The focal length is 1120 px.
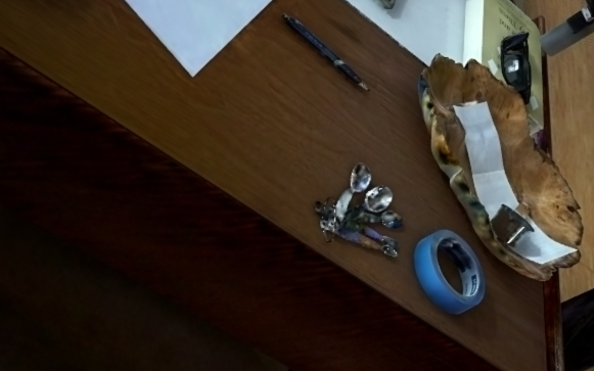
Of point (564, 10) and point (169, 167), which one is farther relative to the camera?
point (564, 10)

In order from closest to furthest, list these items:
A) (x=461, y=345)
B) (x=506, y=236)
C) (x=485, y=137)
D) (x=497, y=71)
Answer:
(x=461, y=345)
(x=506, y=236)
(x=485, y=137)
(x=497, y=71)

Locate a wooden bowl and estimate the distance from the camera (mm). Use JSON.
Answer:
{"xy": [528, 164], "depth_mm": 1474}

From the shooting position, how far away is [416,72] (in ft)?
4.770

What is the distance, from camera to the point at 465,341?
126.3 centimetres

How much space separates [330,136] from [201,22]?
7.68 inches

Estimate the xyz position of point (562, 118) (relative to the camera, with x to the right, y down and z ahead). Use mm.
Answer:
(638, -162, 2662)

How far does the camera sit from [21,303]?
1.377 meters

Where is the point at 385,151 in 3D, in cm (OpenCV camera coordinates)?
(10.5, -4.0, 132.3)

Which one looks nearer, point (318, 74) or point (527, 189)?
point (318, 74)

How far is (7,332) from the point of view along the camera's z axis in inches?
52.98

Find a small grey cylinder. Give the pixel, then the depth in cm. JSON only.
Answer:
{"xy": [553, 43], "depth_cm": 143.4}

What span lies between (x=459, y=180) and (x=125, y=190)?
1.381 ft

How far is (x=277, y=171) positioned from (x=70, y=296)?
0.405 meters

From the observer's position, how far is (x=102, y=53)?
106.9 cm

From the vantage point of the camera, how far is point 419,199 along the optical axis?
4.352ft

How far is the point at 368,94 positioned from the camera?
135.2cm

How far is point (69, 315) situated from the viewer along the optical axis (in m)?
1.417

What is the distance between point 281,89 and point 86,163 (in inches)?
9.93
